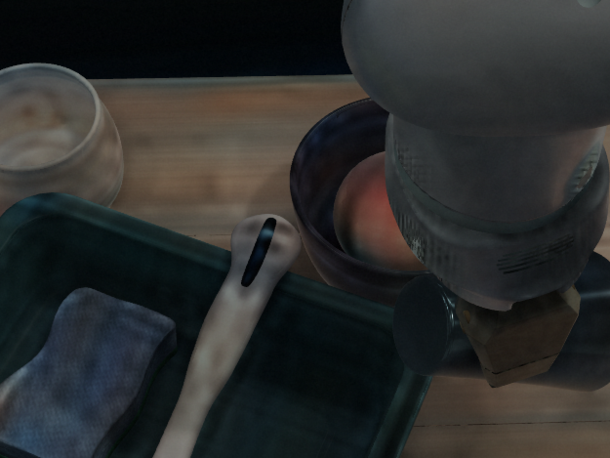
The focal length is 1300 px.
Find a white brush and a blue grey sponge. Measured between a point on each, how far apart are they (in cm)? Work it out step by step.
White brush: at (214, 357), depth ≈ 72.8 cm
Blue grey sponge: at (80, 400), depth ≈ 75.5 cm
Gap across the image ≈ 8.4 cm
Depth gap = 75.5 − 72.8 = 2.7 cm
Total distance = √(gap across the image² + depth gap²) = √(8.4² + 2.7²) = 8.8 cm
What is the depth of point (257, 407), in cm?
78.8
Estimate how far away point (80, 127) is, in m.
0.924
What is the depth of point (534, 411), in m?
0.794
